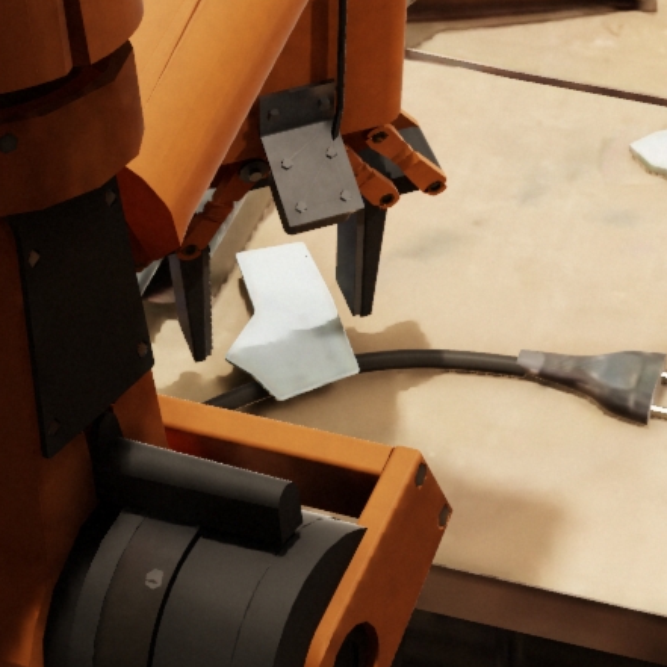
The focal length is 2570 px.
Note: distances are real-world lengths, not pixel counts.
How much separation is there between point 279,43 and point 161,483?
0.166 meters

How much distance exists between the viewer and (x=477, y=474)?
3.176 feet

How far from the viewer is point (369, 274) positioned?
0.977m

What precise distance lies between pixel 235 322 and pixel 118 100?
53.4 centimetres

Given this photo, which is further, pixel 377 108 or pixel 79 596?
pixel 377 108

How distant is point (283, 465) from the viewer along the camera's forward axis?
566 mm

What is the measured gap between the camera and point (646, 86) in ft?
3.715

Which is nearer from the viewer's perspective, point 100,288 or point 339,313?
point 100,288

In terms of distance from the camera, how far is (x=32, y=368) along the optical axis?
0.516 meters

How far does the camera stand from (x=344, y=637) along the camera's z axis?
53.3 centimetres

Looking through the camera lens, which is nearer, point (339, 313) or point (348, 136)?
point (348, 136)

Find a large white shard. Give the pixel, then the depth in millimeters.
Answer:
[289, 353], 1000 millimeters

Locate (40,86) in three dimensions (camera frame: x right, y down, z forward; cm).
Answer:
(-5.6, -4.7, 49.3)

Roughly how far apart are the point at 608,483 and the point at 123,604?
1.495 ft

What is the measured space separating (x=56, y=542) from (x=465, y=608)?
0.430 meters

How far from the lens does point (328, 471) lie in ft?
1.833

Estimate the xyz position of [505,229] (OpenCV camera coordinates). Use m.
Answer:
(0.072, -0.043, 1.067)

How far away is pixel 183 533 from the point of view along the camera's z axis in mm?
535
